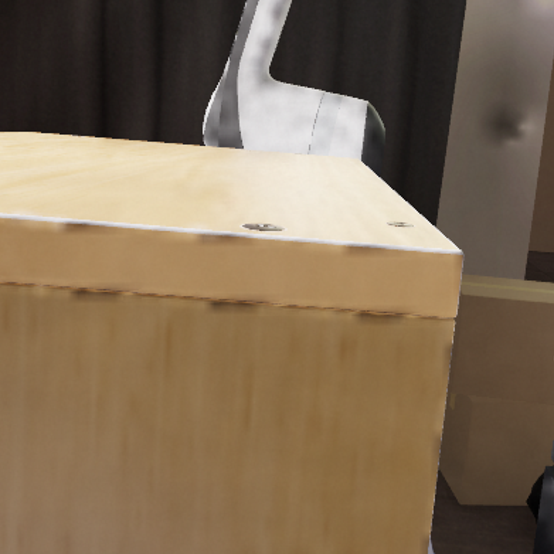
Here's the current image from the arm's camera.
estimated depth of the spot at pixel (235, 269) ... 10.9 centimeters.
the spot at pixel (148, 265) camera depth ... 11.0 centimeters.
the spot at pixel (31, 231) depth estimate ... 11.0 centimeters.
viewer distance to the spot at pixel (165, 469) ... 11.8 centimeters.
